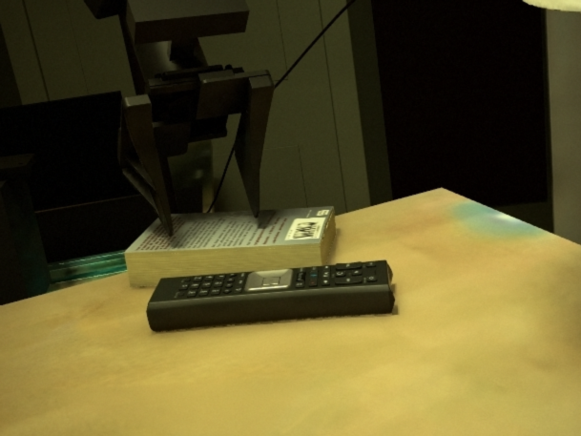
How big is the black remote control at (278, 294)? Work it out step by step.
True size ≈ 18.5 cm
Edge pixels: (148, 305), (391, 286)
Size in the image = √((391 − 148)² + (305 − 286)²) = 244 px
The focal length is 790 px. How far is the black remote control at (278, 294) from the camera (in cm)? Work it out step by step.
Distance from the camera = focal length × true size ÷ size in the image = 790 × 18.5 ÷ 244 = 59.9 cm
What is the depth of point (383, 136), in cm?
245.2
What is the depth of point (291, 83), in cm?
238.0
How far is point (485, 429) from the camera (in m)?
0.464
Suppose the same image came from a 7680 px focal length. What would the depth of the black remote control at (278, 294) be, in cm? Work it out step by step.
Distance from the camera = focal length × true size ÷ size in the image = 7680 × 18.5 ÷ 244 = 582.3 cm
